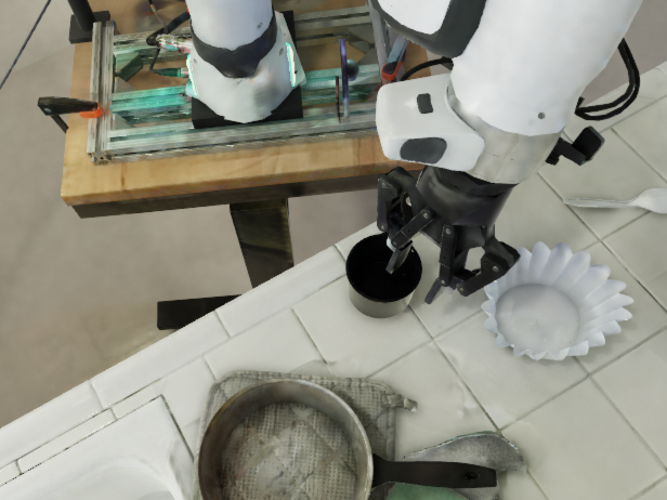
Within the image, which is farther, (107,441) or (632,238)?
(632,238)

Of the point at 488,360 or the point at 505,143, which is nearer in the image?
the point at 505,143

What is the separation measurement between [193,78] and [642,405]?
710 millimetres

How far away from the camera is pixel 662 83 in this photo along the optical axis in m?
0.836

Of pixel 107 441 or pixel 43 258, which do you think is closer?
pixel 107 441

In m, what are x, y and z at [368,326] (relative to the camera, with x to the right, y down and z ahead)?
(0.036, 0.084, 0.692)

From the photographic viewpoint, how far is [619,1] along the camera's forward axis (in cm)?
37.5

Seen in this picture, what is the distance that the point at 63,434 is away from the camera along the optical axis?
0.636m

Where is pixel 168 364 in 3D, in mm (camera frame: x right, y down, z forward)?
(-181, 125, 671)

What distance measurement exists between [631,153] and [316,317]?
42.3 centimetres

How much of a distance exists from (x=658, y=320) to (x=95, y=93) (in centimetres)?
85.5

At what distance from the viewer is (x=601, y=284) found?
65.6 cm

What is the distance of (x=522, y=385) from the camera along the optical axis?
0.665 m

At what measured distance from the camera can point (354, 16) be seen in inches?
42.62

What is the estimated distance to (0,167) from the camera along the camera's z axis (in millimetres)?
1876

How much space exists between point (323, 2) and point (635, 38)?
134.3 centimetres

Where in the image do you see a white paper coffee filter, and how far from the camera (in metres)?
(562, 298), 0.707 metres

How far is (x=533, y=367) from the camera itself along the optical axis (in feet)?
2.212
